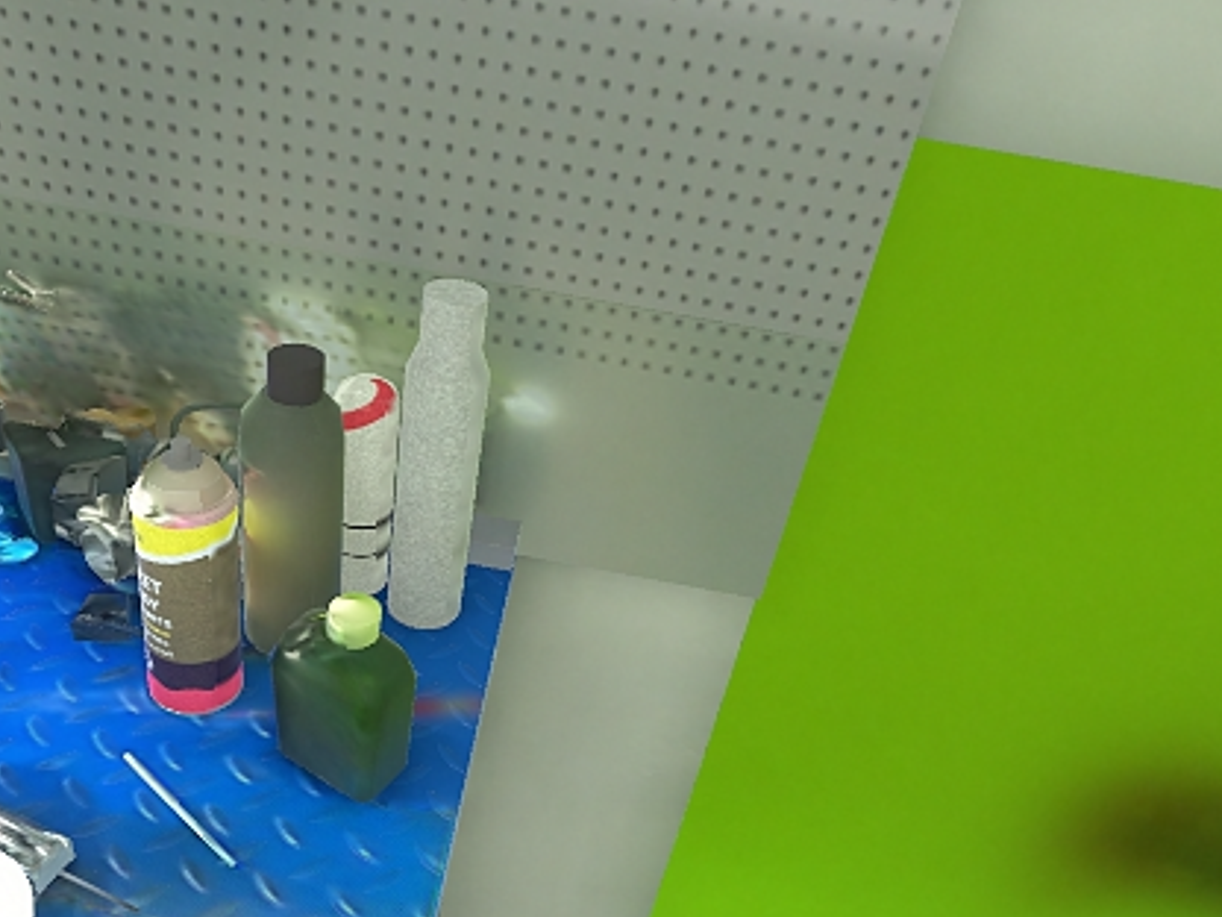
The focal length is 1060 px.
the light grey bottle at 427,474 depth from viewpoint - 76.2 centimetres
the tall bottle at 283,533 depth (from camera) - 72.5 centimetres
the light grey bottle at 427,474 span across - 5.7 centimetres
